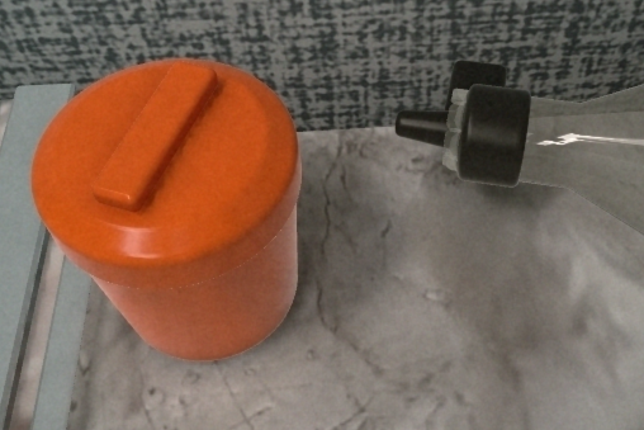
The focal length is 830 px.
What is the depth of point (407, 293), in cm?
25.7
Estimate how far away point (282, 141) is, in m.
0.203
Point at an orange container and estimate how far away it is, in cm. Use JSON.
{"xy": [208, 244], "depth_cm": 18.8}
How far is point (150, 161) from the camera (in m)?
0.190
